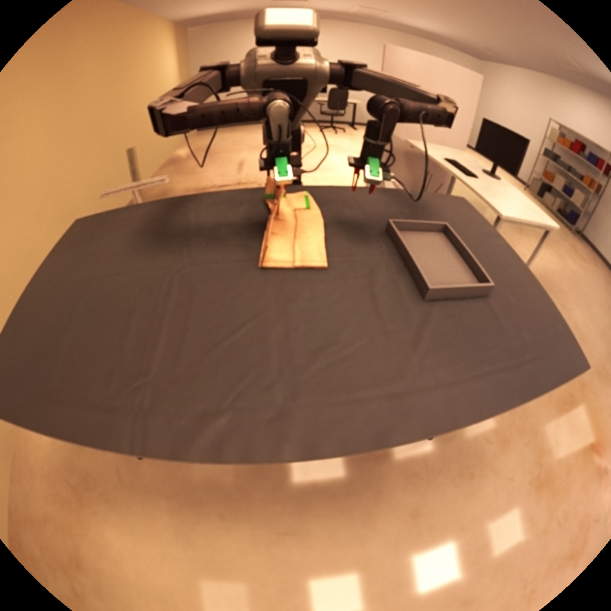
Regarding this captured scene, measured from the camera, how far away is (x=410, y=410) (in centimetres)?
39.9

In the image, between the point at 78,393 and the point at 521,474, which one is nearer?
the point at 78,393

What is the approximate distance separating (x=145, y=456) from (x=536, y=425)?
6.650 ft

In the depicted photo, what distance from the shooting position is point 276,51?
540 millimetres

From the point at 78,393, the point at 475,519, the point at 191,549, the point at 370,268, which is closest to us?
the point at 78,393

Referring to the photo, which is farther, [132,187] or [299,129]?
[132,187]

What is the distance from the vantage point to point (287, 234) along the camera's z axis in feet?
2.263

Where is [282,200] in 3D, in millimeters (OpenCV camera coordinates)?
(-75, -343, 819)

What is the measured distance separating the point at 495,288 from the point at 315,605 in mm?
1458

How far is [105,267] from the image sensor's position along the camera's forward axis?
0.618 m

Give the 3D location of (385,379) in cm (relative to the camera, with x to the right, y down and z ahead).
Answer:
(14.1, 12.9, 43.9)

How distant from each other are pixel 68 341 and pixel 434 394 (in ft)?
2.627

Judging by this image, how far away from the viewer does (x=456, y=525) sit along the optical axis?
84.4cm

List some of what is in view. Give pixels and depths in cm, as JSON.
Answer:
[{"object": "box", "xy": [431, 258], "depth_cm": 66.1}]

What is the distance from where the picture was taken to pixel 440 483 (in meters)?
1.011

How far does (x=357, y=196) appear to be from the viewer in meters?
0.887

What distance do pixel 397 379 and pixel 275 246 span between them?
0.429m

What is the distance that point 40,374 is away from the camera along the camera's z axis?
0.383m
